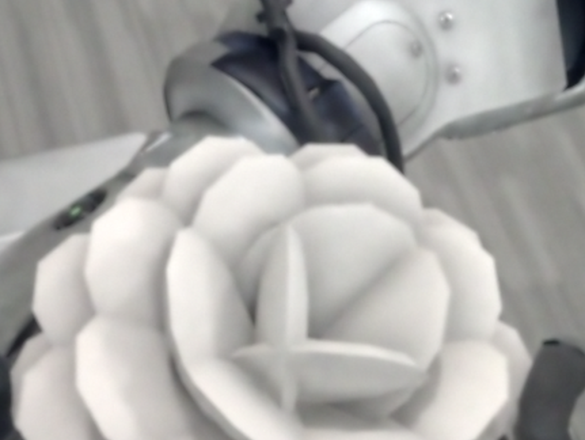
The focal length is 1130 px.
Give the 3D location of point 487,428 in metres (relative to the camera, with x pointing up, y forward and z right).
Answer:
(-0.022, 0.117, 0.021)

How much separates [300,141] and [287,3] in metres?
0.034

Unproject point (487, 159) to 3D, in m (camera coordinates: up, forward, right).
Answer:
(0.088, 1.635, 0.285)

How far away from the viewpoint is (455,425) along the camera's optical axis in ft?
0.349

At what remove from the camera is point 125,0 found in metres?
1.610

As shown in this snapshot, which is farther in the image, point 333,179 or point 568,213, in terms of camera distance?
point 568,213

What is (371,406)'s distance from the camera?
0.354ft

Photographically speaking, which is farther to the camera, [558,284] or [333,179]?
[558,284]

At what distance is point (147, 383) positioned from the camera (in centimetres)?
10.7

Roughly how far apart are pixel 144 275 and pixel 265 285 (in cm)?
1.4

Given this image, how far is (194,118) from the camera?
0.972 ft

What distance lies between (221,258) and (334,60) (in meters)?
0.174

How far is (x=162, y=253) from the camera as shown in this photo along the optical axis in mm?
115

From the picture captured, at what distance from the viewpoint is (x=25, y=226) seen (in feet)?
1.232

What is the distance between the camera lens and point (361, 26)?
0.295 metres

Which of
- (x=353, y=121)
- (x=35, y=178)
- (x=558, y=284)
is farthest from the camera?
(x=558, y=284)

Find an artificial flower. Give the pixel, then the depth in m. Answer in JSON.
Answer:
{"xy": [244, 318], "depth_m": 0.113}

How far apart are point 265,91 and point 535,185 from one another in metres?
1.401
